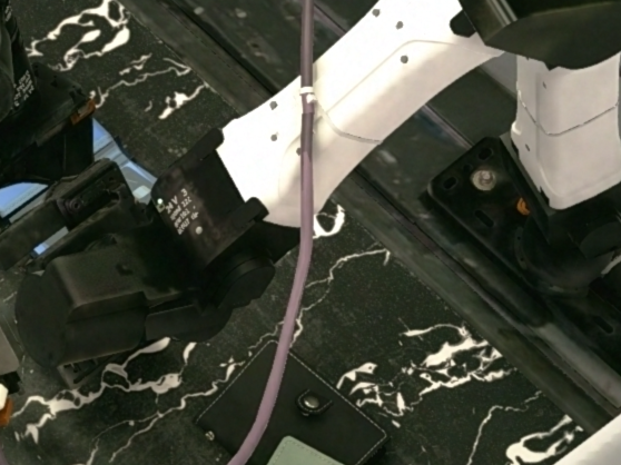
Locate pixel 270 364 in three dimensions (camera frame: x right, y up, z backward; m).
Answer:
(-0.026, -0.086, -2.149)

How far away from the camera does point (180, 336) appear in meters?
1.980

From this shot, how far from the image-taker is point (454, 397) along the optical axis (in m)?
2.174

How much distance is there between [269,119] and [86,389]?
31.7 cm

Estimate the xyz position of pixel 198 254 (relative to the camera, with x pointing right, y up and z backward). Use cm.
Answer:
(-6.5, -1.3, -192.0)

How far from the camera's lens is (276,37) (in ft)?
7.589

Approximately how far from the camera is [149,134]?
2.253 meters

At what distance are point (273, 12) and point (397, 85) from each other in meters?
0.473

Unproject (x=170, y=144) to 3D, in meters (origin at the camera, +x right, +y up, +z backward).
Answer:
(-0.096, 0.061, -2.251)

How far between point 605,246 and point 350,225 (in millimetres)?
194

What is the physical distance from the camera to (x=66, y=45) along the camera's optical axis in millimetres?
2283

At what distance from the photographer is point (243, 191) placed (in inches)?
75.05

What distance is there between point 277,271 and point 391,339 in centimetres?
9.0

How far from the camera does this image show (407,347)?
219.0cm

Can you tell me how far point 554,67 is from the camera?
1.914 metres

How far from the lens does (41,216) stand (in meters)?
2.064
